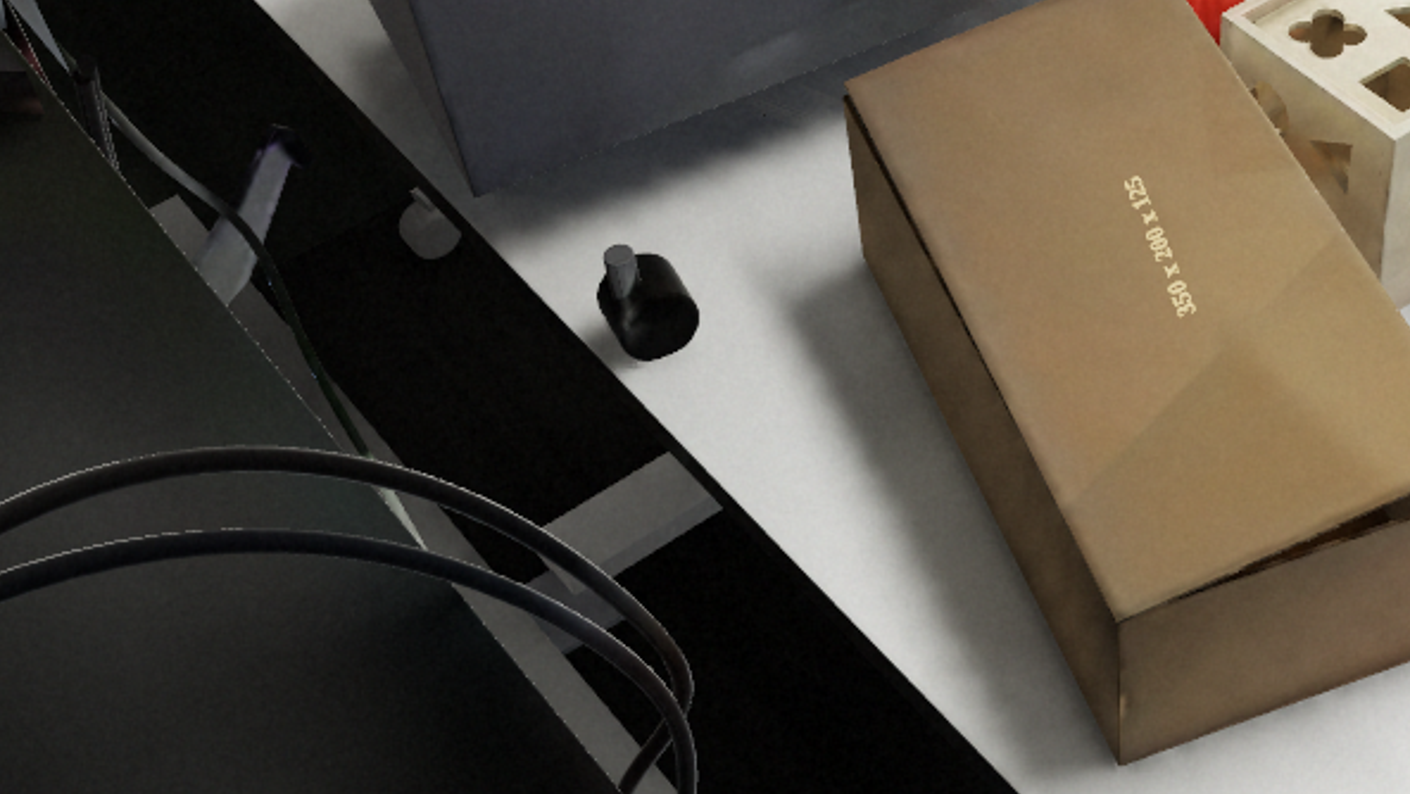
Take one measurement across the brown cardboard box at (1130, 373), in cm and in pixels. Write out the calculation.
Actual size ≈ 24.6 cm
Endpoints: (963, 458), (1362, 258)
Apparent size = √((1362 - 963)² + (458 - 258)²) = 446 px
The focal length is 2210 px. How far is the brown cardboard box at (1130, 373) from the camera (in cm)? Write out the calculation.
Distance from the camera = focal length × actual size / apparent size = 2210 × 24.6 / 446 = 121.9 cm
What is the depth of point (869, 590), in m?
1.181
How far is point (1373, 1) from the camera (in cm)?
127.2
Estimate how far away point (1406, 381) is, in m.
1.051
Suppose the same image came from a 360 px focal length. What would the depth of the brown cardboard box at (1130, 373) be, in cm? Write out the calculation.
Distance from the camera = focal length × actual size / apparent size = 360 × 24.6 / 446 = 19.9 cm
